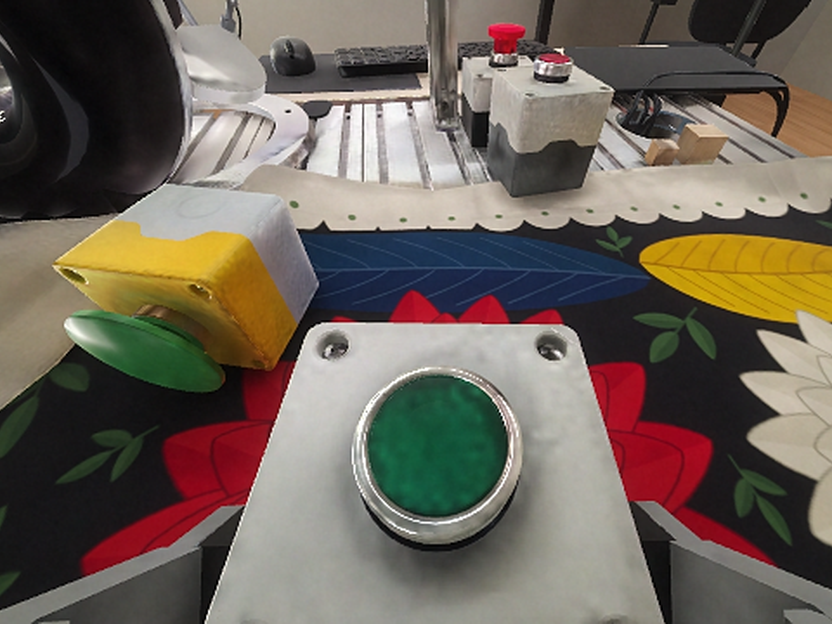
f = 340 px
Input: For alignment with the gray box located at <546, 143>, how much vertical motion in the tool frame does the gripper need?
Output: 197 millimeters up
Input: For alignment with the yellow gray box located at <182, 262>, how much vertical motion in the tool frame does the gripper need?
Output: 75 millimeters up
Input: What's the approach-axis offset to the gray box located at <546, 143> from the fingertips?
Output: 179 millimeters
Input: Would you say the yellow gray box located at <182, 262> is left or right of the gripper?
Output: left
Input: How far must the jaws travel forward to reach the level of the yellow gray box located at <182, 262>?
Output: 57 millimeters
